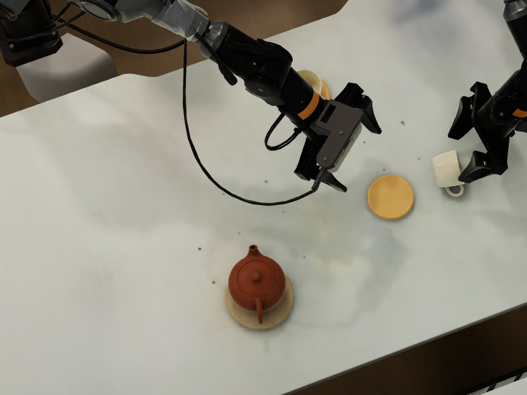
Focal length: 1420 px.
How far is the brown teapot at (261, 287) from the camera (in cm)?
213.0
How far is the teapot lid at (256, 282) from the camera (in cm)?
214.9
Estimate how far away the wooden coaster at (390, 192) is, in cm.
231.5
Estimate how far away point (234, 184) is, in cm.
225.6
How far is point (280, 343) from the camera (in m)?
2.18
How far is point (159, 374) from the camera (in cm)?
216.6
